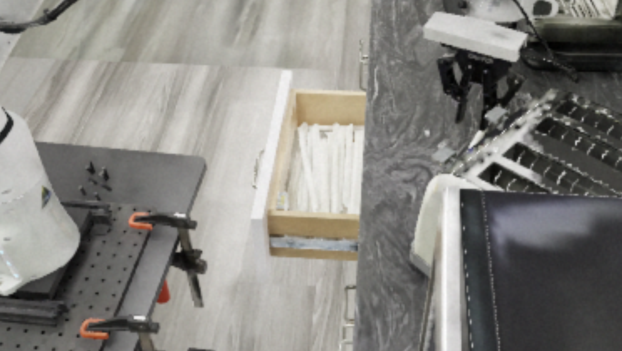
1. Which object has the greater depth, the white drawer near x=276, y=229 or the wrapped straw near x=325, y=147?
The wrapped straw
2. Which object has the greater depth, the spot at pixel x=15, y=19 or the spot at pixel x=318, y=47?
The spot at pixel x=318, y=47
3. Which object has the greater depth, the spot at pixel x=388, y=238 or the spot at pixel x=442, y=296?
The spot at pixel x=388, y=238
4. Which object has the greater depth, the spot at pixel x=89, y=345 or the spot at pixel x=168, y=104?
The spot at pixel x=168, y=104
5. distance camera the spot at pixel x=599, y=35
49.7 inches
